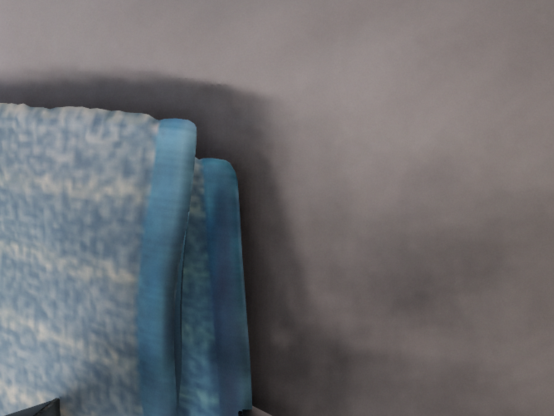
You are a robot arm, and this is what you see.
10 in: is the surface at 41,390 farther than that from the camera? Nope.
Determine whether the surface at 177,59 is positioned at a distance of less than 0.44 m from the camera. Yep.
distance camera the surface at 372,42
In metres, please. 0.171 m.
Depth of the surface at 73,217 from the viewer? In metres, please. 0.184 m.
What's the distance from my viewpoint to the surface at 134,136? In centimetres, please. 17.5 cm.
